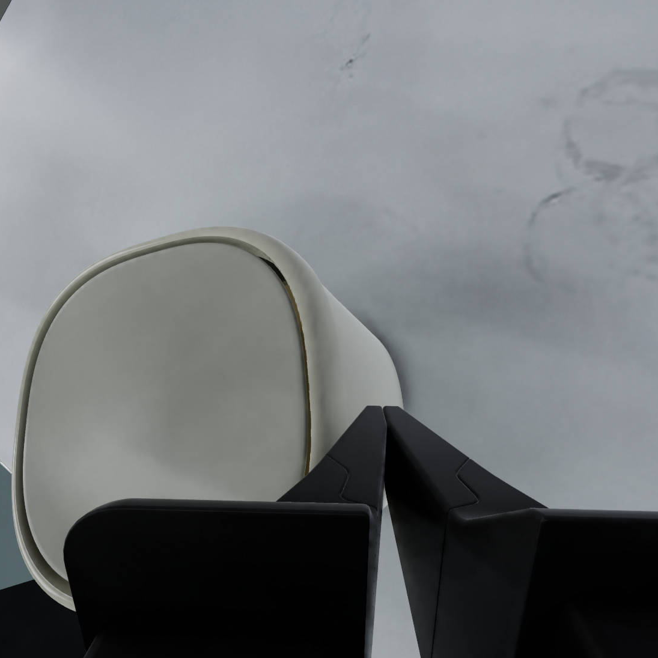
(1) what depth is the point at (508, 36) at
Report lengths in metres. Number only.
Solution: 0.278
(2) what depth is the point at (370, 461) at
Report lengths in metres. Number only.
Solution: 0.075
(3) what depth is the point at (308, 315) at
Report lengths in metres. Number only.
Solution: 0.130
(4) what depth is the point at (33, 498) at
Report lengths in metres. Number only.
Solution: 0.152
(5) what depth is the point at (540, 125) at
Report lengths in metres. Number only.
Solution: 0.257
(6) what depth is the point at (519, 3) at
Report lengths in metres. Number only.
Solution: 0.281
